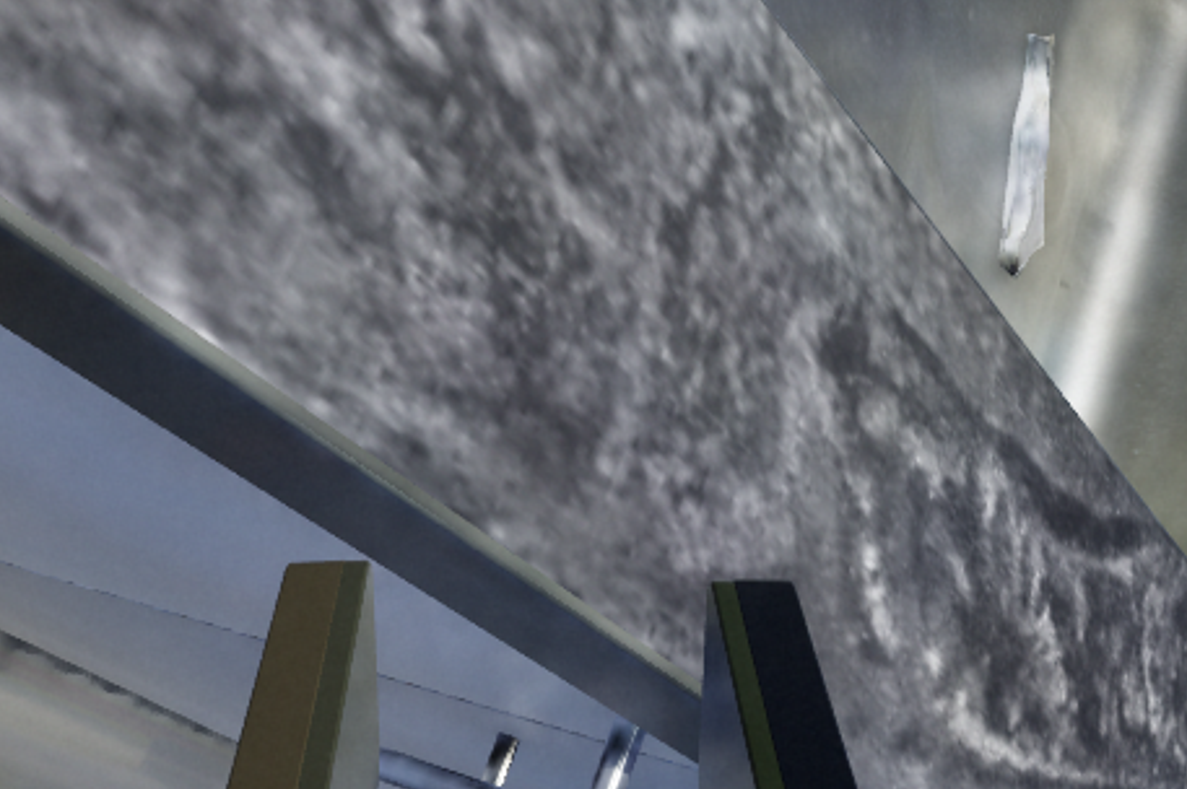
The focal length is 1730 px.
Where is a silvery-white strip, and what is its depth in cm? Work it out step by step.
Pixel: (1032, 227)
Edge pixels: (1017, 277), (1045, 36)
Span in pixels = √((1045 - 1017)² + (277 - 36)²) = 243 px
Physical span ≈ 8.9 cm
Depth = focal length · physical span / span in pixels = 1730 · 8.9 / 243 = 63.4 cm
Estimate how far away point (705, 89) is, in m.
0.236
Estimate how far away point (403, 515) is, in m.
0.206
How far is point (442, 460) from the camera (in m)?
0.201
